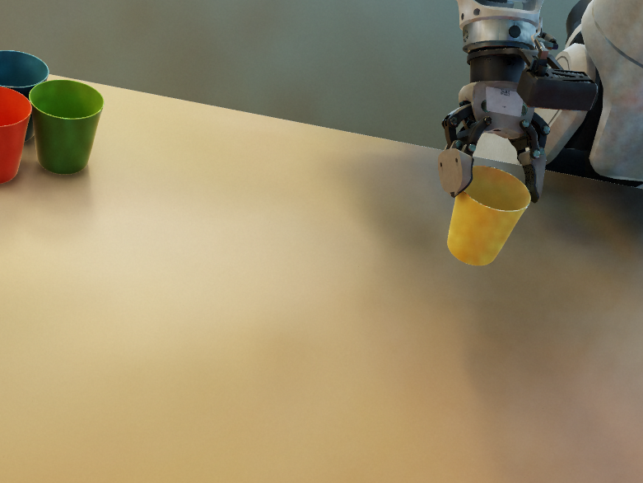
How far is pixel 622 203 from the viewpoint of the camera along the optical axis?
1.324 metres

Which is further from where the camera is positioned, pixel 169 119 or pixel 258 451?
pixel 169 119

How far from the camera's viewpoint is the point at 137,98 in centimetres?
126.5

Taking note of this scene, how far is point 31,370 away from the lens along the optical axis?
89.2cm

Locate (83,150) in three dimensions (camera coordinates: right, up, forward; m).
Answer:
(-0.262, 0.101, 1.096)

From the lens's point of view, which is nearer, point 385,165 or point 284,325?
point 284,325

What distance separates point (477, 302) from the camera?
43.11 inches

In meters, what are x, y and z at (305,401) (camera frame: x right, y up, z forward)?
(-0.014, -0.152, 0.929)

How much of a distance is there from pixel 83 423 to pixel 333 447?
0.220m

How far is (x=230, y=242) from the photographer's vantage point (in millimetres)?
1084

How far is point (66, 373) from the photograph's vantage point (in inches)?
35.33

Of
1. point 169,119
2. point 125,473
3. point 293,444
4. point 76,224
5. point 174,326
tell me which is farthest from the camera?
point 169,119

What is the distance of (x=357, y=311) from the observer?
1.041 m

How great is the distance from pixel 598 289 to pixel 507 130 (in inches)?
11.28

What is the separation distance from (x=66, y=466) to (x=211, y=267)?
28.9 cm

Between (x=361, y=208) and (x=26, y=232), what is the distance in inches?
15.14

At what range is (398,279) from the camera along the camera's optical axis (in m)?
1.096
